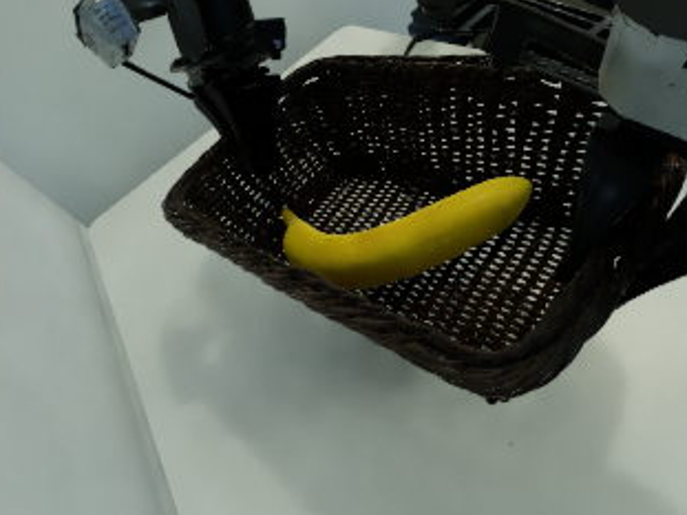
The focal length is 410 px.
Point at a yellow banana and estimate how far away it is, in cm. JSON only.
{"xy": [469, 217], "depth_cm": 25.6}
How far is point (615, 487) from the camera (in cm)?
24.6
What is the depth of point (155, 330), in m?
0.48
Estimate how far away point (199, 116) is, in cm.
76.8
